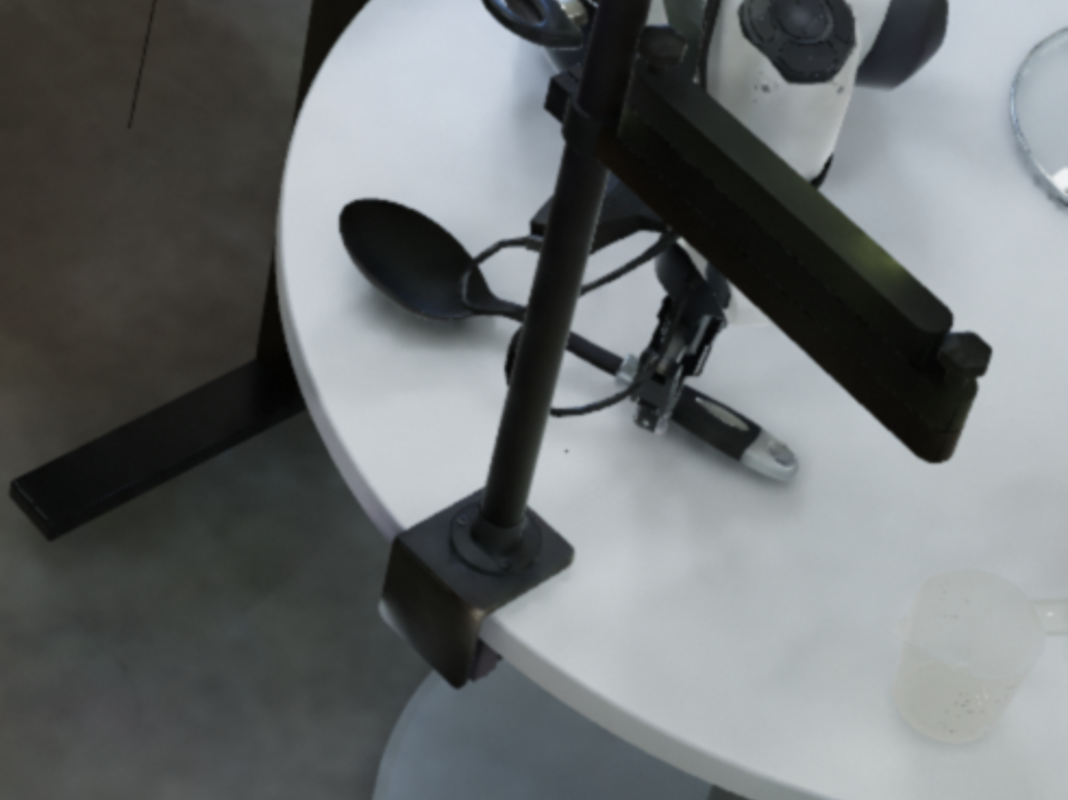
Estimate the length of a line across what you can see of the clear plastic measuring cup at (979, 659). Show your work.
Actual size ≈ 10.1 cm
Opposite edges: (979, 569), (979, 738)
Apparent size = 738 - 569 = 169 px
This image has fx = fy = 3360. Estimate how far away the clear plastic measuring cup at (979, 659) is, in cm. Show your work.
Depth = focal length · actual size / apparent size = 3360 · 10.1 / 169 = 200.8 cm
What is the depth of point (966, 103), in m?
2.44
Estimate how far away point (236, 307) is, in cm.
319.8
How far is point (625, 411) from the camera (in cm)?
217.7
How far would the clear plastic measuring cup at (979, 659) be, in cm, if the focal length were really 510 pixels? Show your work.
Depth = focal length · actual size / apparent size = 510 · 10.1 / 169 = 30.5 cm
